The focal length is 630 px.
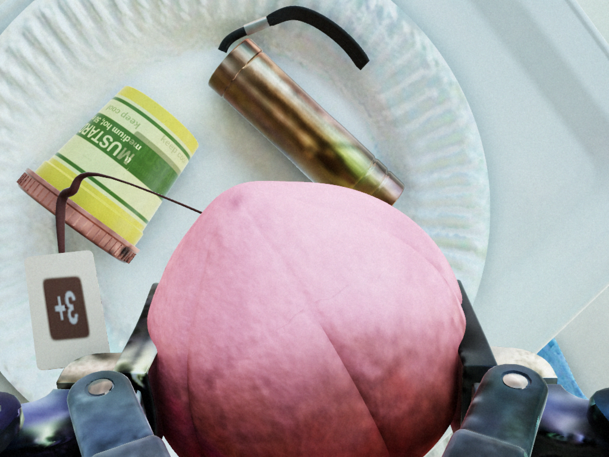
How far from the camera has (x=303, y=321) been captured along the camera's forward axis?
0.395ft

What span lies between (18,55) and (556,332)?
0.26 meters

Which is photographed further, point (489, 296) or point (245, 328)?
point (489, 296)

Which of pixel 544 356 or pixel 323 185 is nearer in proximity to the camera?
pixel 323 185

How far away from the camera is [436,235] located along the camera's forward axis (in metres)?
0.28

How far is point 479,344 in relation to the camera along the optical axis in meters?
0.13

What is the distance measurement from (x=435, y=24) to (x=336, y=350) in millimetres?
206

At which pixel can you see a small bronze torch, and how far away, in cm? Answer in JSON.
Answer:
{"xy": [325, 143], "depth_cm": 25.3}

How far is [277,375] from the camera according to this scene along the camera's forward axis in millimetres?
119

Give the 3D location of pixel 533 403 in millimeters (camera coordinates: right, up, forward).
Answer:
(41, -31, 113)

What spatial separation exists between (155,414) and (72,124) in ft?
0.56

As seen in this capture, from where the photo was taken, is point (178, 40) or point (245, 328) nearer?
point (245, 328)

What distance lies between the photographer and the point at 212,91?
0.27 metres

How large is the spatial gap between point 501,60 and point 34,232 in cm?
21.8

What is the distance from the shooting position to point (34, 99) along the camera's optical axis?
25.3 centimetres

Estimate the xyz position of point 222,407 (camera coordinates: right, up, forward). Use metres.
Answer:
(-0.016, -0.035, 0.123)

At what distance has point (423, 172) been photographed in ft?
0.90

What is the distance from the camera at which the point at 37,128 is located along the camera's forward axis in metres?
0.26

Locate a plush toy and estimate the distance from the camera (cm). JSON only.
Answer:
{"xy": [254, 346], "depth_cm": 12.0}
